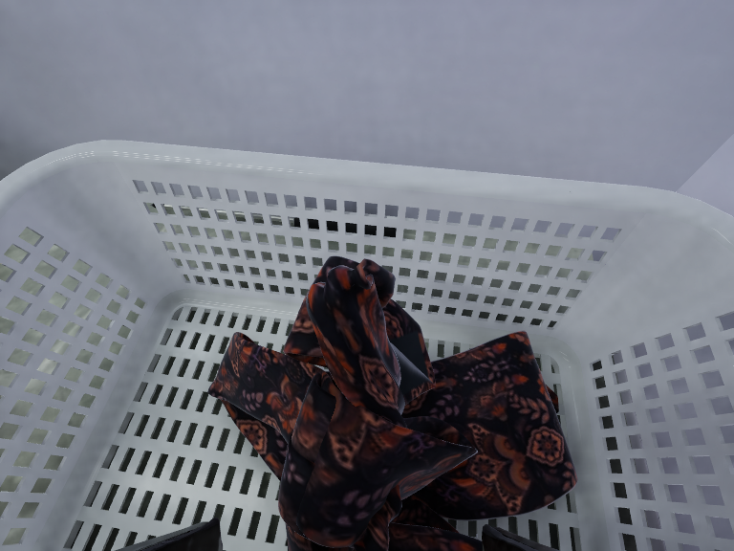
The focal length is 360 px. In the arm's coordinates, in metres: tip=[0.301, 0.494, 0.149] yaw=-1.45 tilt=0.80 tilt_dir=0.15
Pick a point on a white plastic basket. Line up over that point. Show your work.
White plastic basket: at (85, 208)
Where the gripper would land: (356, 509)
Offset right in the picture ≈ -0.149 m
Offset up in the picture ≈ 0.139 m
Picture right, in the arm's axes = (cos(yaw), sin(yaw)) = (cos(-1.45), sin(-1.45)) = (0.121, -0.993)
Picture up, in the arm's axes = (-sin(yaw), cos(yaw)) = (0.993, 0.121)
Move = offset right * picture right + offset up * picture up = -0.149 * (0.121, -0.993) + 0.139 * (0.993, 0.121) = (0.120, 0.165) m
New position = tip + move = (0.301, 0.494) + (0.120, 0.165) = (0.421, 0.659) m
Distance to move = sqrt(0.120^2 + 0.165^2) = 0.204 m
Lined up before the move (within 0.02 m)? 0.204 >= 0.02, so no
